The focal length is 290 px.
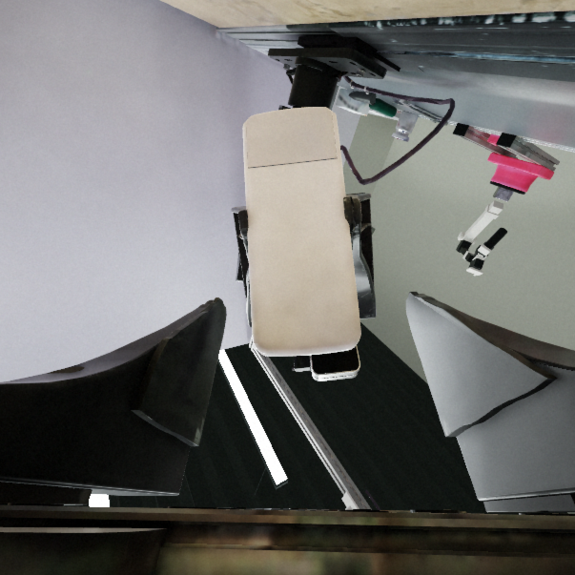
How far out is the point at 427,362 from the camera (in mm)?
126

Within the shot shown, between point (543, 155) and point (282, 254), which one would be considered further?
point (543, 155)

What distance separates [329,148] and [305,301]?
83mm

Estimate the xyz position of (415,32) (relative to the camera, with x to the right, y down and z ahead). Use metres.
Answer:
(0.121, -0.241, 0.249)

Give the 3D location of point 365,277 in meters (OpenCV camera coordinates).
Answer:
(0.057, -0.010, 0.206)

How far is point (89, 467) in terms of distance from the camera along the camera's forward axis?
74mm

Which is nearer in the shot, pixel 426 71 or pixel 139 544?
pixel 139 544

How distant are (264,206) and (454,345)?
10.7 centimetres

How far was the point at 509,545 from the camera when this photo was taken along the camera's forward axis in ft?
0.096

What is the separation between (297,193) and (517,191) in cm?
97.3

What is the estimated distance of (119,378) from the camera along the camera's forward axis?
3.27 inches

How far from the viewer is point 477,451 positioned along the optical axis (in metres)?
0.101

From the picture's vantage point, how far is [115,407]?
0.269 ft

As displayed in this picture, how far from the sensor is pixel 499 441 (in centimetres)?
8.7

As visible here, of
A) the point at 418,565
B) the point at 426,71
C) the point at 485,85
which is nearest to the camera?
the point at 418,565

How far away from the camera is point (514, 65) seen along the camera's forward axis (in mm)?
239

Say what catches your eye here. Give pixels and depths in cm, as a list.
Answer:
- white remote control [307, 195]: 14.9 cm

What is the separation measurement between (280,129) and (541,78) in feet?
0.926
